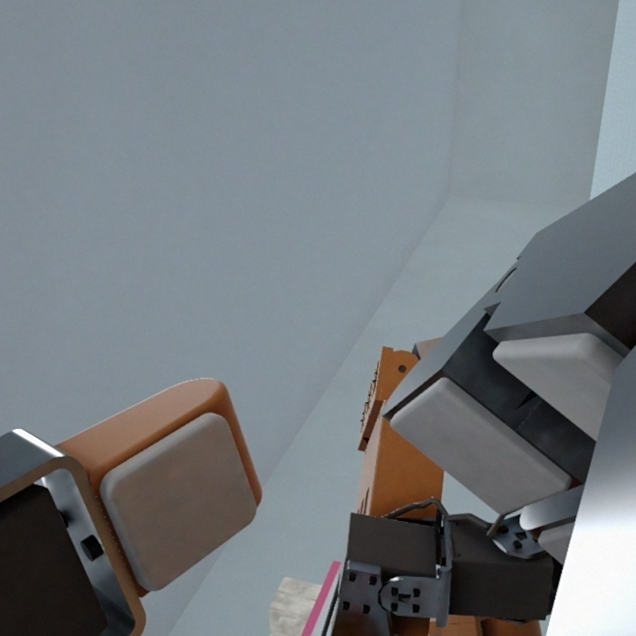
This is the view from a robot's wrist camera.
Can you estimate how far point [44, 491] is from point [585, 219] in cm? 9 centimetres
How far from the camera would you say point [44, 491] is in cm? 11 centimetres
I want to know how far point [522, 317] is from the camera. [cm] 8 centimetres
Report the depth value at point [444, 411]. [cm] 12 centimetres
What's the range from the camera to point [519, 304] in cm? 9 centimetres
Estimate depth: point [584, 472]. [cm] 12 centimetres
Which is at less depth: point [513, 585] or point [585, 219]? point [585, 219]
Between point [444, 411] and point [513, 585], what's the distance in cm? 24 centimetres
